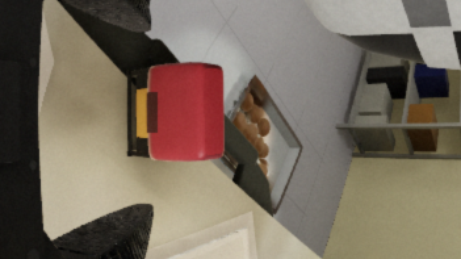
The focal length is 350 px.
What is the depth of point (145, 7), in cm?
16.2
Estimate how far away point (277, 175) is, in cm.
198.9
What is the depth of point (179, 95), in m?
0.233
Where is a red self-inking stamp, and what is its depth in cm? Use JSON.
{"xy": [195, 107], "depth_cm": 22.6}
